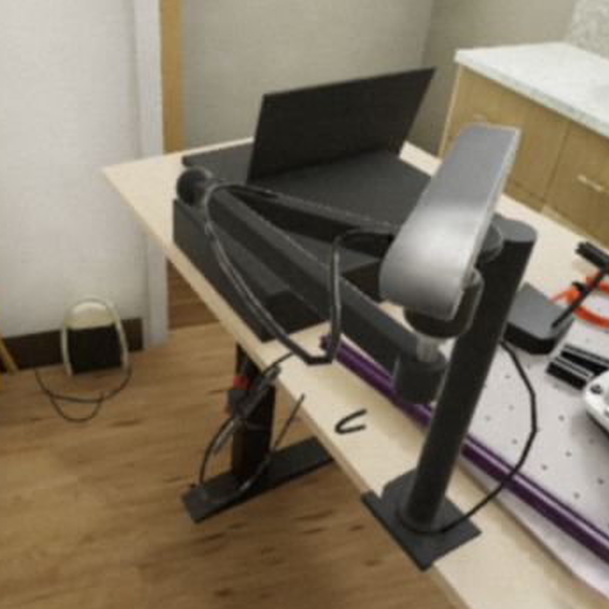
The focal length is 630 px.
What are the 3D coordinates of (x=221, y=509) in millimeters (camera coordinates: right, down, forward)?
(-212, 486, 1514)

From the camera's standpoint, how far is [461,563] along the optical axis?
0.668 meters

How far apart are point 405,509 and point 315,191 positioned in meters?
0.566

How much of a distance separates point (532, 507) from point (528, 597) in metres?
0.095

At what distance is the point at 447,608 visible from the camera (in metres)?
1.485

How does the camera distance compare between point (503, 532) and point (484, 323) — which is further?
point (503, 532)

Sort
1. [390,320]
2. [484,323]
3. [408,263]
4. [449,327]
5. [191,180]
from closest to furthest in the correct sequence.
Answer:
[408,263]
[449,327]
[390,320]
[484,323]
[191,180]

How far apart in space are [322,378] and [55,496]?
3.398 feet

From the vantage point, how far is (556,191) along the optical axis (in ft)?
6.111

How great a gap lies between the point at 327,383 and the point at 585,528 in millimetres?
314

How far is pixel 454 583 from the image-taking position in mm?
650

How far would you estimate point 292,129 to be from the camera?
41.84 inches

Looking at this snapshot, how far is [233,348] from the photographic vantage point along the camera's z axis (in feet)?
6.803

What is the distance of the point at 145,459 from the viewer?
167.4 centimetres

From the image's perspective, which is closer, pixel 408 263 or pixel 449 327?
pixel 408 263

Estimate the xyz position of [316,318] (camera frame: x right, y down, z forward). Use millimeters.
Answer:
(9, 17, 920)

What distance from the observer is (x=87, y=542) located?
1.462 m
